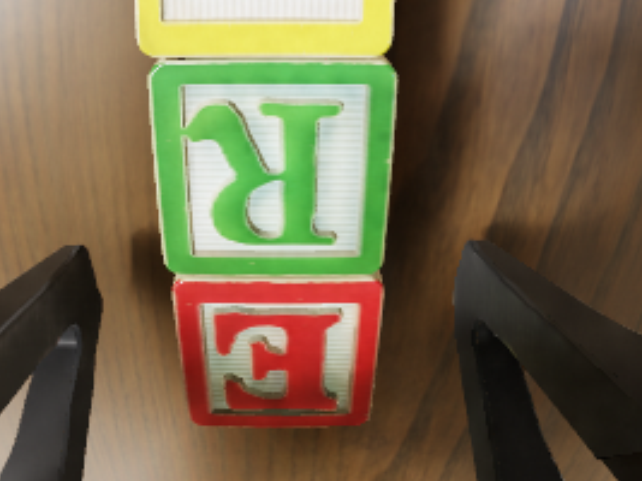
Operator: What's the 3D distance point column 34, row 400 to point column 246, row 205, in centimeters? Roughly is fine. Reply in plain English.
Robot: The actual distance between point column 34, row 400 and point column 246, row 205 is close to 5 centimeters.
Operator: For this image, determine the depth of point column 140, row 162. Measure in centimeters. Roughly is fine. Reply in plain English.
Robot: The range from the camera to point column 140, row 162 is 10 centimeters.
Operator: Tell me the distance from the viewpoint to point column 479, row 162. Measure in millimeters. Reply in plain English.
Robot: From where the picture was taken, point column 479, row 162 is about 106 millimeters away.
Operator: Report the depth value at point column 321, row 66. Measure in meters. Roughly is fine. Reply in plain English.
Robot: From the viewpoint of this photo, point column 321, row 66 is 0.07 meters away.
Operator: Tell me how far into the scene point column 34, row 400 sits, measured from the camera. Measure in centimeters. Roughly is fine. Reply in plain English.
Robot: The camera sees point column 34, row 400 at a depth of 8 centimeters.
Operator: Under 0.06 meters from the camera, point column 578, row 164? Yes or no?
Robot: No
